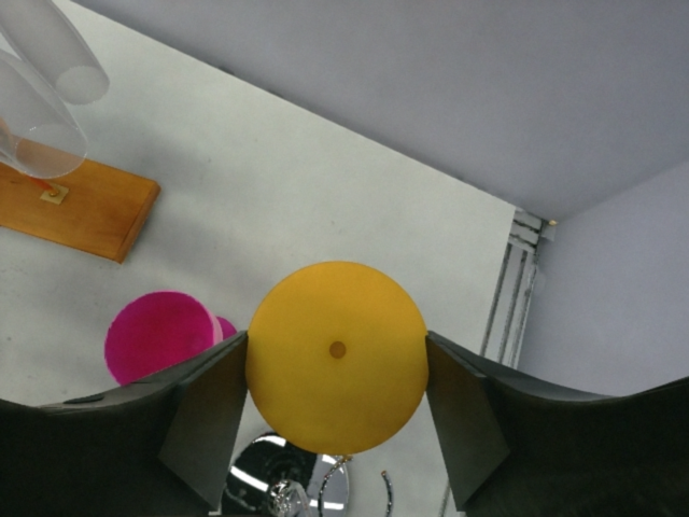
- For this image, determine the depth of pixel (x=370, y=285).
- 14.2 cm
- Determine the distance from pixel (x=370, y=285) to the yellow wine glass near (x=346, y=382).
- 4.1 cm
- Please tell me the depth of the yellow wine glass near (x=346, y=382) as seen from the camera.
- 13.2 cm
- Is the distance from the camera to pixel (x=674, y=1) smaller than the distance from the camera to pixel (x=210, y=93)? True or false?
- True
- From where this photo was taken, how far away is pixel (x=455, y=256)?
- 51.7 cm
- Compute the depth of pixel (x=517, y=378) in camera coordinates.
- 8.5 cm
